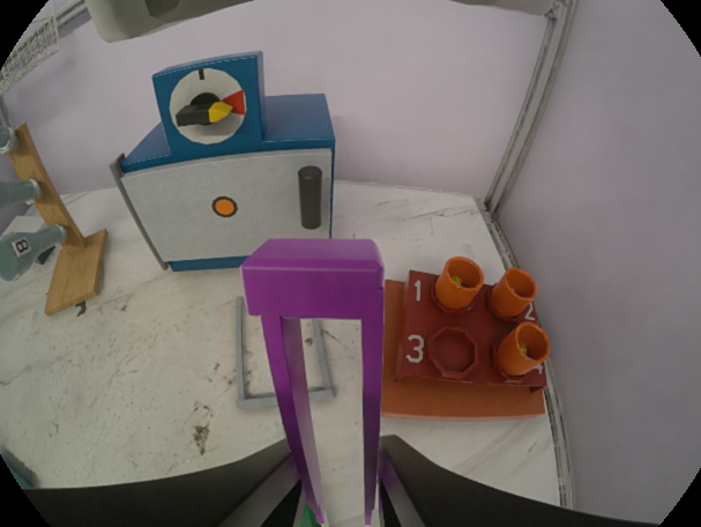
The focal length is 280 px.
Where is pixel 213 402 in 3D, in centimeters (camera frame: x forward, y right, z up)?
(20.9, -12.5, -12.6)

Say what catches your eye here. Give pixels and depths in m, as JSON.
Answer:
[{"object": "tweezers", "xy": [343, 269], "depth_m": 0.038}, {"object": "draining rack", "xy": [74, 259], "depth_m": 0.275}, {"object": "furnace", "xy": [225, 132], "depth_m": 0.184}, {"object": "orange cup", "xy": [522, 363], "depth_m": 0.172}, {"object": "flask", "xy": [53, 237], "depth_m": 0.212}]

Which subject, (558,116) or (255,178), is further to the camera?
(558,116)

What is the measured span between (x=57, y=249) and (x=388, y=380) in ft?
1.912

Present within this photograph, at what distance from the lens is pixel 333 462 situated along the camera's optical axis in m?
0.188

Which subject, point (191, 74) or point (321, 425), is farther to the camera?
point (321, 425)

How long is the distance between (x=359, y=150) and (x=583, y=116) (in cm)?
34.0

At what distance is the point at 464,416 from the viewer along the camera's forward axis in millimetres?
196

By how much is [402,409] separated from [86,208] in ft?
2.103

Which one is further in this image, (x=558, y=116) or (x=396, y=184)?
(x=396, y=184)

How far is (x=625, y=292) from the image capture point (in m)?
0.181

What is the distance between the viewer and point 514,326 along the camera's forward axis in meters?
0.226

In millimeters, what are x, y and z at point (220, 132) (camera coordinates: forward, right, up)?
(183, -102, 102)

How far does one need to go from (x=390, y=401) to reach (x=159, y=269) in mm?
310

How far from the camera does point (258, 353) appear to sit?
24.7cm

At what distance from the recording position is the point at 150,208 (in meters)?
0.210

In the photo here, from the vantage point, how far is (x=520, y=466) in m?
0.179

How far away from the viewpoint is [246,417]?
0.674 ft
